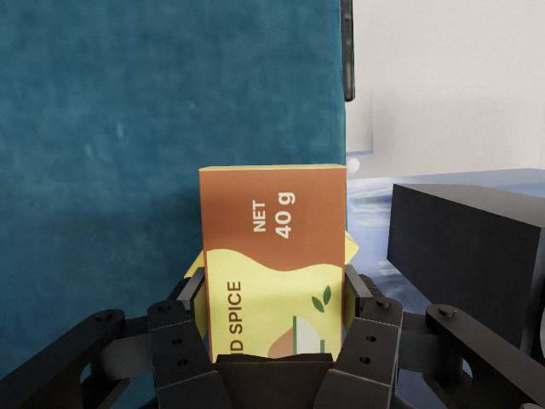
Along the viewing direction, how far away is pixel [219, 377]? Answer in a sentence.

The camera is separated from pixel [219, 377] by 0.063m.

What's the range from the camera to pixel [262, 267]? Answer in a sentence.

Looking through the camera, pixel [262, 267] is about 0.131m away.

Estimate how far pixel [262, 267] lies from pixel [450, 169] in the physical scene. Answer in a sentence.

The Euclidean distance from pixel [450, 169] to pixel [262, 267] measures 0.938m.

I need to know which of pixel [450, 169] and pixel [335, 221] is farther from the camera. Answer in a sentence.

As for pixel [450, 169] and pixel [335, 221], the farther away is pixel [450, 169].

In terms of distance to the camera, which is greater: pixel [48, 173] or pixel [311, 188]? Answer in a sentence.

Between pixel [48, 173] and pixel [311, 188], the object deeper in the scene is pixel [48, 173].

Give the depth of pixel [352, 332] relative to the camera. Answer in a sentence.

The camera is separated from pixel [352, 332] by 0.082m.

